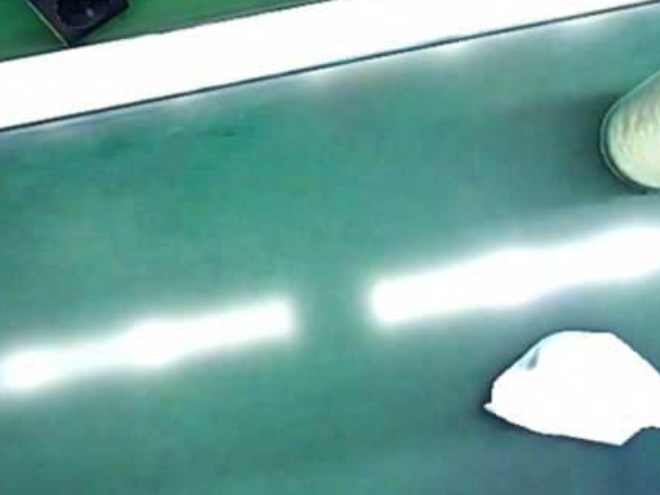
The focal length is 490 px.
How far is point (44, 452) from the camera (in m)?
0.345
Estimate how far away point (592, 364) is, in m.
0.298
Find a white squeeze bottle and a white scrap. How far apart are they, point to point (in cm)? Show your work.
White squeeze bottle: pixel (652, 142), depth ~ 30.9 cm
White scrap: pixel (548, 395), depth ~ 30.0 cm
Offset across the image ~ 17.2 cm
Depth offset = 30.9 - 30.0 = 0.9 cm
Total distance = sqrt(offset across the image**2 + depth offset**2) = sqrt(17.2**2 + 0.9**2) = 17.2 cm
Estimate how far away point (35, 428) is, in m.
0.347
